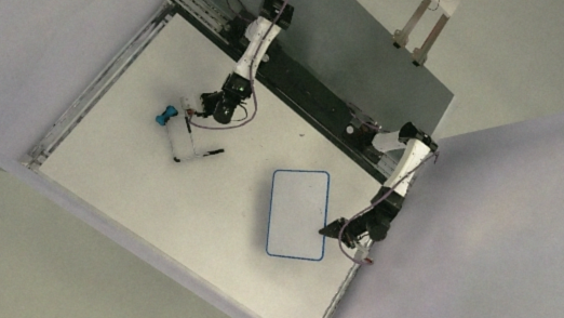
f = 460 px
Input: Between the whiteboard near x=287, y=239 and pixel x=550, y=136, how far is it? No need to be exact.
Output: 3 ft.
Input: Between pixel x=443, y=105 and pixel x=407, y=134, how far is it? No need to be exact.
Output: 2 ft.
Input: Between pixel x=320, y=202 and pixel x=250, y=155, how far is it? No need to be exact.
Output: 1 ft.
